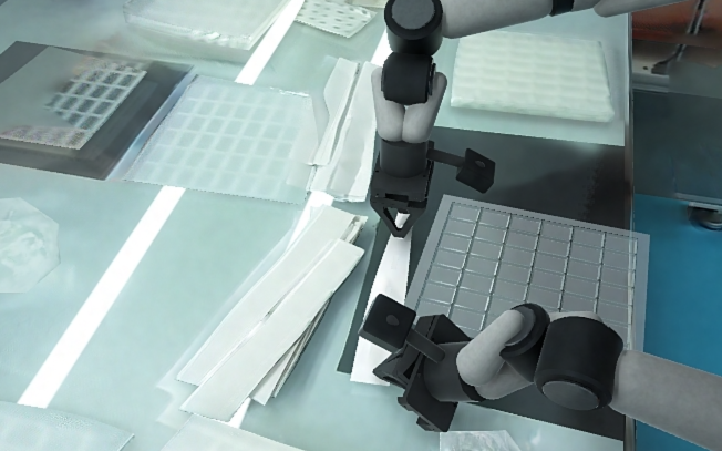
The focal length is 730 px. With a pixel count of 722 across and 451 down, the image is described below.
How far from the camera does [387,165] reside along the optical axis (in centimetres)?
85.5

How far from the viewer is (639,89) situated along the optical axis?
177.6cm

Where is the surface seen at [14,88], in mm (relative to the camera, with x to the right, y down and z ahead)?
(-575, -228, 1226)

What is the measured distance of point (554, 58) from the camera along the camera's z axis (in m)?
1.240

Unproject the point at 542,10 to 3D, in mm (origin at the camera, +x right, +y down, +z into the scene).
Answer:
(198, -234, 799)

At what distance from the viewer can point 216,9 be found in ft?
4.519

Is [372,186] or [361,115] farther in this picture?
[361,115]

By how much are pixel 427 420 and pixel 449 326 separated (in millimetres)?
97

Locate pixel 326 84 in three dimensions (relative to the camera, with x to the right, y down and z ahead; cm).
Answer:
(-5.7, -23.0, 120.2)

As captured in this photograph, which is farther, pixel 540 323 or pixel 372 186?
pixel 372 186

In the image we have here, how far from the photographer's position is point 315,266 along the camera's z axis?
35.31 inches

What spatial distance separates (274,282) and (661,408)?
47.7 cm

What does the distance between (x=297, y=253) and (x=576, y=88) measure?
0.559 metres

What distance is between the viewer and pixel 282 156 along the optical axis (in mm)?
1081

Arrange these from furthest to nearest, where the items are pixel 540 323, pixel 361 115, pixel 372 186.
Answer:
pixel 361 115 > pixel 372 186 > pixel 540 323

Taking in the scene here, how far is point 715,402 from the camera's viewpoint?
55.9 centimetres

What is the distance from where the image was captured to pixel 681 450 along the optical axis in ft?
5.104

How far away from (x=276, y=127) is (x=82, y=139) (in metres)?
0.294

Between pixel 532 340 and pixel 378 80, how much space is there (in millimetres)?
355

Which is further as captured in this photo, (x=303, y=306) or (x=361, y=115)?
(x=361, y=115)

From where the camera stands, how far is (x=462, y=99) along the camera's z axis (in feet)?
3.802

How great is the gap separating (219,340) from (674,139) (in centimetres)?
144.7

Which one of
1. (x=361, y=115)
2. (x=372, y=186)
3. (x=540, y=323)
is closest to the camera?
(x=540, y=323)
